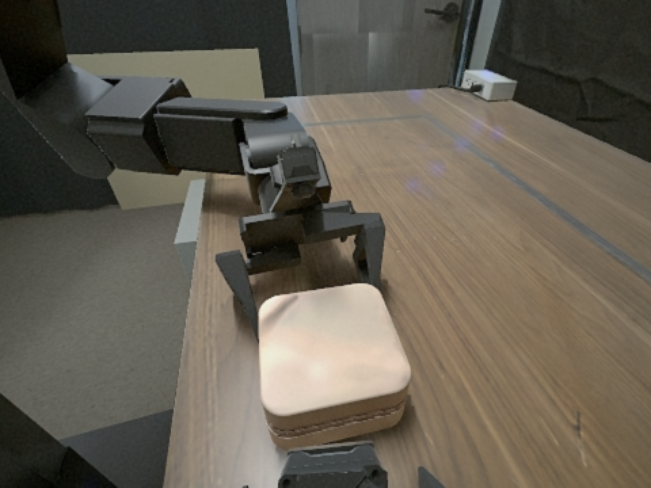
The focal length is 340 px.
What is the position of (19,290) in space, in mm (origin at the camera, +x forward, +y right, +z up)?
(1633, -1352, -209)

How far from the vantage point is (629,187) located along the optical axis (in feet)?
1.597

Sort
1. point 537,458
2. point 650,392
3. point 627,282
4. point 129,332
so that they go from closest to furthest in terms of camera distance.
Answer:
point 537,458, point 650,392, point 627,282, point 129,332

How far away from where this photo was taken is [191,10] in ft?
5.396

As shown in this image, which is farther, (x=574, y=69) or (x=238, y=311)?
(x=574, y=69)

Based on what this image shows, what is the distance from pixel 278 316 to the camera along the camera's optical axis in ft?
0.846

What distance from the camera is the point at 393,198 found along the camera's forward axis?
48.2 cm

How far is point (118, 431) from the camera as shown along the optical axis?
861mm

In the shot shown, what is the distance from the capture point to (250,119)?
0.382 m

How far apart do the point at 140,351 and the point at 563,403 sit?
142.9 cm

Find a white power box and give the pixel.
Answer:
[499, 92]

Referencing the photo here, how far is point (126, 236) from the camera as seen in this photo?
1933 mm

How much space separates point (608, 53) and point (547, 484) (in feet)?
2.788

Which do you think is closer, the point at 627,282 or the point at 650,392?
the point at 650,392

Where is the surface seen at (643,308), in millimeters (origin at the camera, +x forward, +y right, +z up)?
(308, 307, -62)

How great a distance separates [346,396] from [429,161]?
464 mm

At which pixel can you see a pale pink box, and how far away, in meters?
(320,354), 0.230 meters

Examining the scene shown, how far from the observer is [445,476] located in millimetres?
212

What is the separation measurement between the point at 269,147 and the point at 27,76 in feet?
0.971
